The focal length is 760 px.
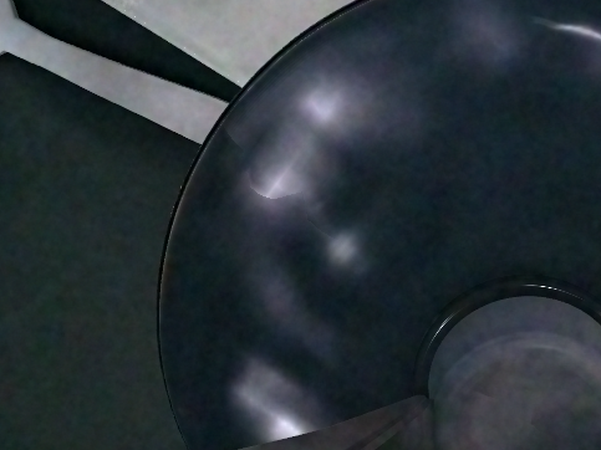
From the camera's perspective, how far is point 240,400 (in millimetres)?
119

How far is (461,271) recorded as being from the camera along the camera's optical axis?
0.343ft

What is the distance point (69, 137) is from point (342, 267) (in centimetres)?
14.0

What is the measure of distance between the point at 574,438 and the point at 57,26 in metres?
0.180

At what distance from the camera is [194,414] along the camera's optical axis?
0.124 m

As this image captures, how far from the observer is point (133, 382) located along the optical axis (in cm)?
24.0

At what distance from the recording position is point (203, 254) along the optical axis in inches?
4.58

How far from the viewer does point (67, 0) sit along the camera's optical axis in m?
0.221

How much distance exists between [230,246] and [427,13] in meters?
0.043

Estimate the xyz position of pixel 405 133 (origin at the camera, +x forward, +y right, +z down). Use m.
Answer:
(0.103, 0.014, -0.012)

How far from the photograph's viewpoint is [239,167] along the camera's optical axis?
0.368 ft

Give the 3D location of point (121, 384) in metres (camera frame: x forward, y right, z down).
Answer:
(0.241, -0.050, 0.047)

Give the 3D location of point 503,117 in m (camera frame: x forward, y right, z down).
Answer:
(0.099, 0.027, -0.015)

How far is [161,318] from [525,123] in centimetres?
6.3

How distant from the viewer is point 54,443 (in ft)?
0.817

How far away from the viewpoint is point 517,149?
99 millimetres
